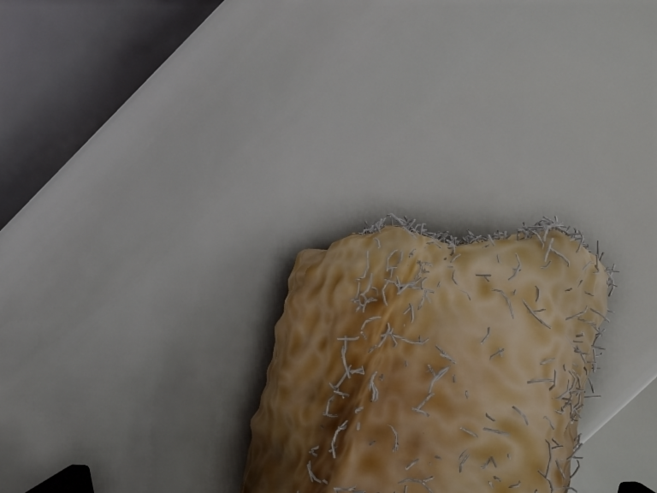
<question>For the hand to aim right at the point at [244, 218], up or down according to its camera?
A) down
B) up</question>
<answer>B</answer>
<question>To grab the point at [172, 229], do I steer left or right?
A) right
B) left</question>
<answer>B</answer>
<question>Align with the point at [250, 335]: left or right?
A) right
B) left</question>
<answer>B</answer>
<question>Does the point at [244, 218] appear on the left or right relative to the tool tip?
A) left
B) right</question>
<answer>A</answer>
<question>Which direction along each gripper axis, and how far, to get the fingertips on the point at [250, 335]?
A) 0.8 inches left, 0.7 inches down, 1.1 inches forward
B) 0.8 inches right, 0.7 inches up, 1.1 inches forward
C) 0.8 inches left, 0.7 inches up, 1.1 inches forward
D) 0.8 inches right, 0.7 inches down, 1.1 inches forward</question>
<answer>C</answer>
